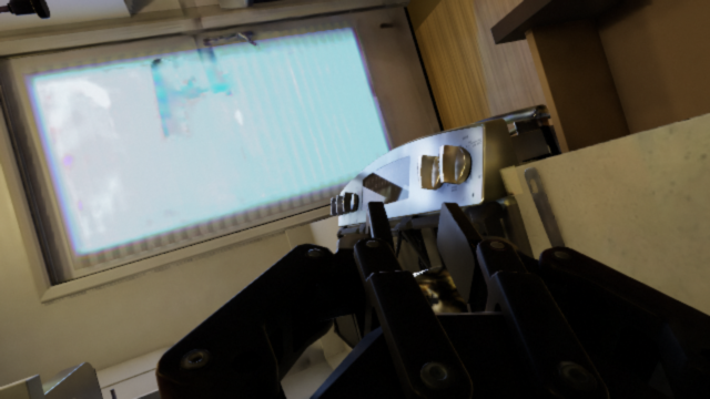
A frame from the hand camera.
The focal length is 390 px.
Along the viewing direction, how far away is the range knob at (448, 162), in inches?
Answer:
It's roughly 21.4 inches from the lens.
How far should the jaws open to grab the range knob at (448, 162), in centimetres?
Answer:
4.6 centimetres
